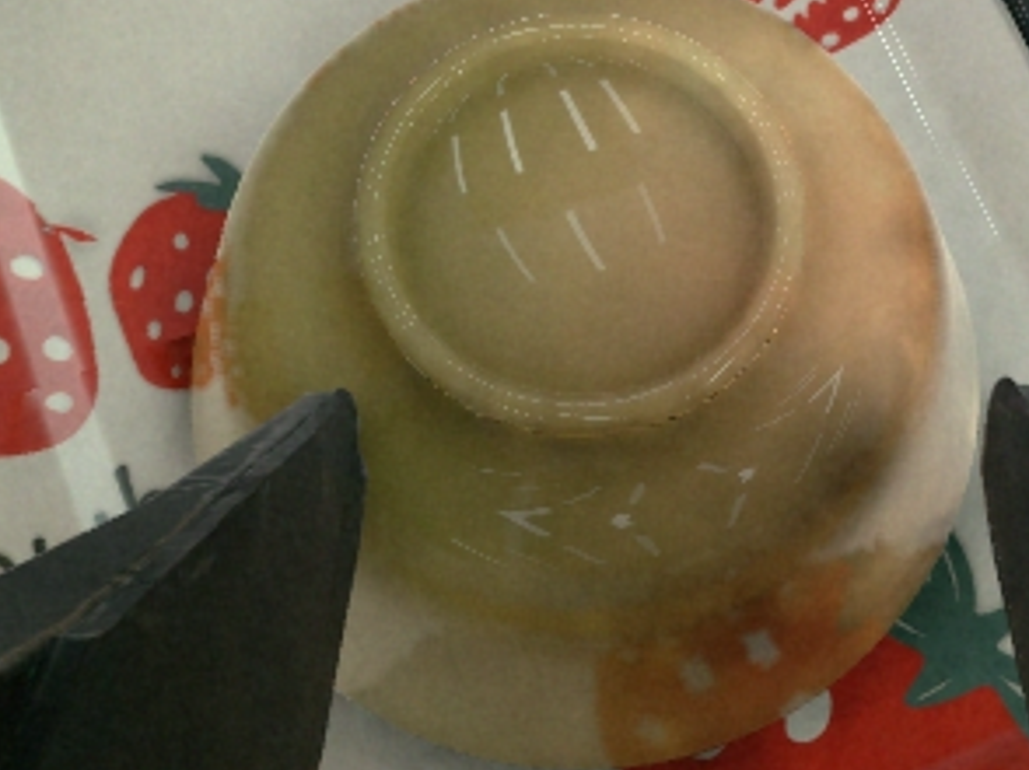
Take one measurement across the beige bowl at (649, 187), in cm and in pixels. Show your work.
Physical size ≈ 11.5 cm
Edges: (373, 21), (802, 706)
Size in pixels = sqrt((802 - 373)^2 + (706 - 21)^2) = 808 px
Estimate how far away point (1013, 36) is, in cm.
22.5
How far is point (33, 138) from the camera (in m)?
0.222
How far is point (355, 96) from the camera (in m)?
0.166
